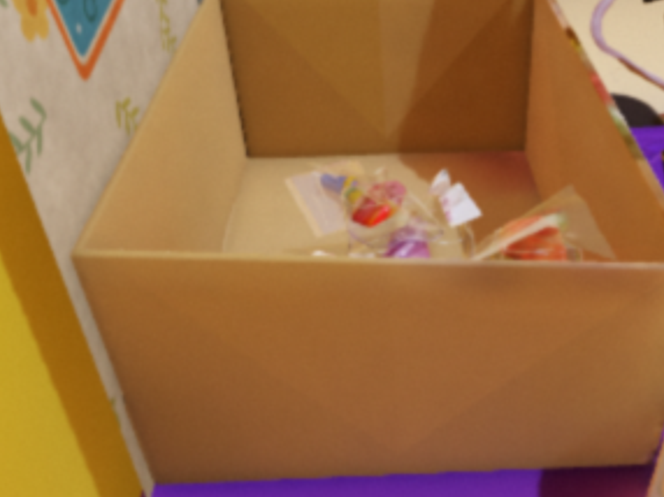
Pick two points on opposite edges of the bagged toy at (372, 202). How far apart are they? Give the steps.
Physical size ≈ 5.0 cm
Endpoints: (346, 226), (396, 181)
Apparent size = √((396 - 346)² + (226 - 181)²) = 67 px
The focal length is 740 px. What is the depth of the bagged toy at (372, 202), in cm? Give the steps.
Distance = focal length × physical size / apparent size = 740 × 5.0 / 67 = 55.2 cm
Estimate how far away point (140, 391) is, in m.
0.414
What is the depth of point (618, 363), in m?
0.394
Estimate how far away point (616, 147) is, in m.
0.460
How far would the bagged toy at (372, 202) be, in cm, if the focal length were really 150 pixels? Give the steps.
Distance = focal length × physical size / apparent size = 150 × 5.0 / 67 = 11.2 cm
